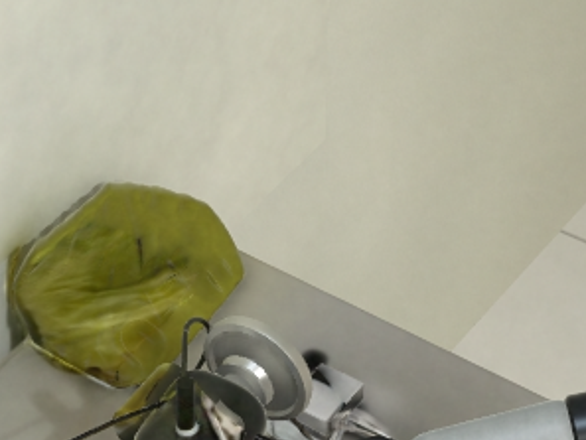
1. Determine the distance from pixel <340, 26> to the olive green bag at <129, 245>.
0.47 metres
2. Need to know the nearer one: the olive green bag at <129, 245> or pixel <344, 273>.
The olive green bag at <129, 245>
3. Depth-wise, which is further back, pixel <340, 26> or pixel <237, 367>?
Pixel <340, 26>
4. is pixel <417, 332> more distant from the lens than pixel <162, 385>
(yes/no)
Yes
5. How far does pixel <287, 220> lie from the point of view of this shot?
3.16 metres
